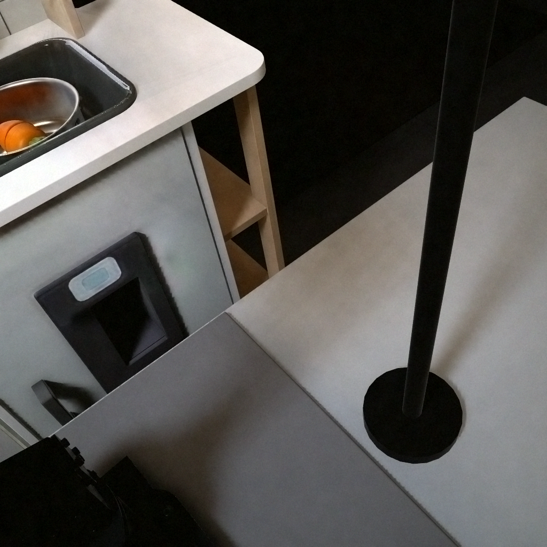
**Which lies at a shorter distance from the camera: pixel 392,47 or pixel 219,477?**
pixel 219,477

**What's the camera's distance to pixel 343,420 (inches)?**
16.5 in

**What's farther from the viewpoint: pixel 282,343 or pixel 66,542?**
pixel 282,343

**I want to know how far pixel 95,346 is from the camera. (in inches)**
23.0 in

**Please tell me the depth of pixel 32,111 as seen from the camera. (in inches)**
23.0 in

**Between pixel 392,47 and pixel 32,111, how far is it (inches)?**
46.8 in

